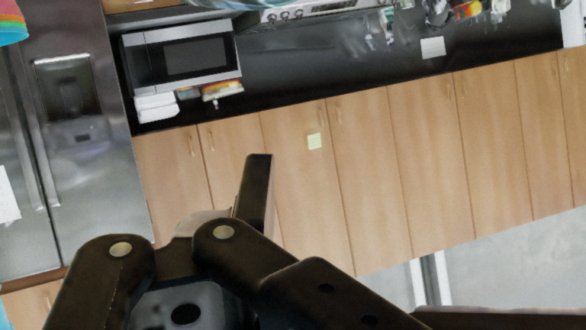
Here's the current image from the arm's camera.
### How should I move — left/right, up/down — so the gripper aims at the spot at (2, 309)?
The offset is 14.0 cm left and 6.1 cm down.

### Fingertips to the spot at (274, 0), what's the distance?
About 34.1 cm straight-line.

### how much further forward from the jaw tips to the spot at (2, 309)
About 0.8 cm, forward only.

